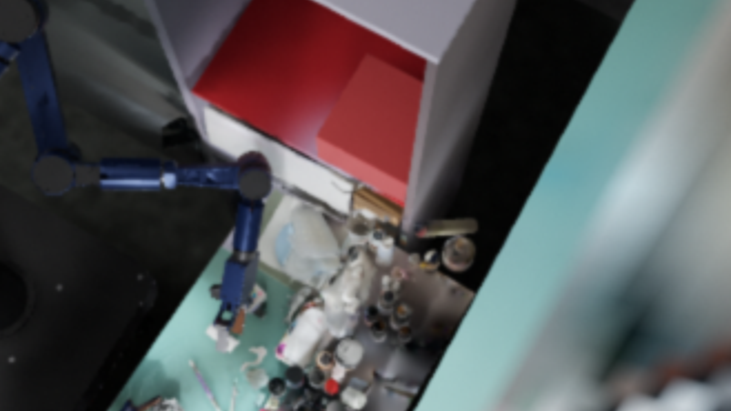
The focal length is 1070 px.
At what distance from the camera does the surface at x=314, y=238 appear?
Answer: 221 centimeters
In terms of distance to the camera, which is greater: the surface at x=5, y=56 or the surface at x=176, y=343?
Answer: the surface at x=176, y=343
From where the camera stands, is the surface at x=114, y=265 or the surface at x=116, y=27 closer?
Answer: the surface at x=116, y=27
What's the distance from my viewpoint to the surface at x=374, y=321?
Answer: 212 centimeters
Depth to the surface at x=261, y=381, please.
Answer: 215 centimeters
